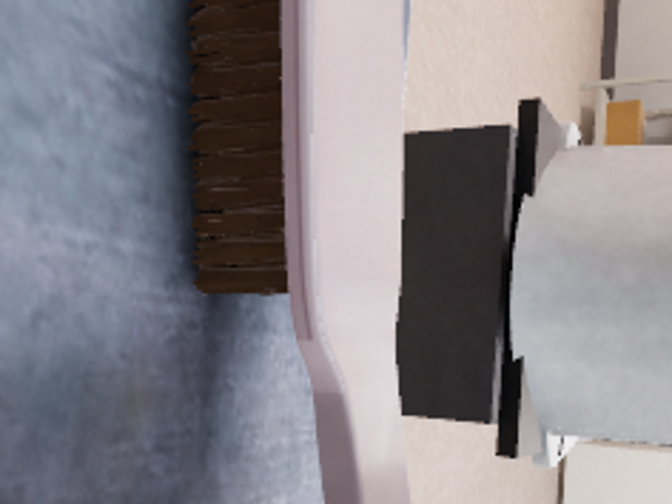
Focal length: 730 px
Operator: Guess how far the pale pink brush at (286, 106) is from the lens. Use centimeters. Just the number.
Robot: 13.6
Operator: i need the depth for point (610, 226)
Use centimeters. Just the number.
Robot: 32.2
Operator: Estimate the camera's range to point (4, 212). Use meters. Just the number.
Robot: 0.119
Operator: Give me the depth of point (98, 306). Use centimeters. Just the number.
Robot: 13.3
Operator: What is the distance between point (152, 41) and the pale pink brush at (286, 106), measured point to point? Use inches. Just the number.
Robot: 1.2
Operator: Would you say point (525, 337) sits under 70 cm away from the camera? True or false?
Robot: true
